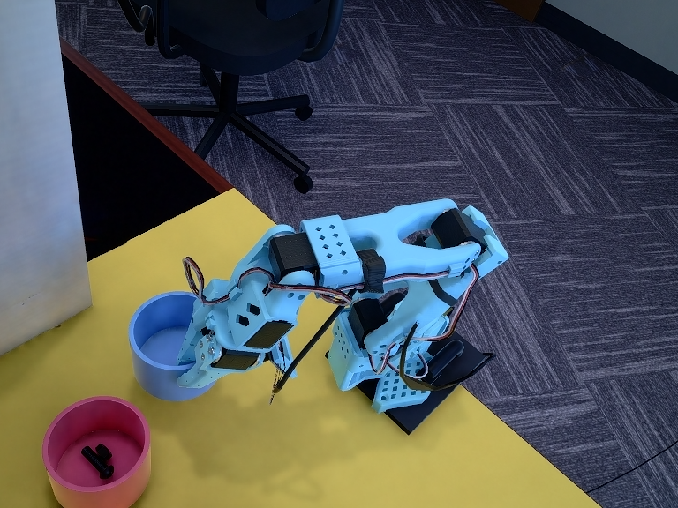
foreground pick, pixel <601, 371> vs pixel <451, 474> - Pixel <451, 474>.
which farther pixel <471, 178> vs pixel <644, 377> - Pixel <471, 178>.
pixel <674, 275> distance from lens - 2.01 metres.
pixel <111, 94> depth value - 0.87 metres.
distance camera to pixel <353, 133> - 2.17 metres.
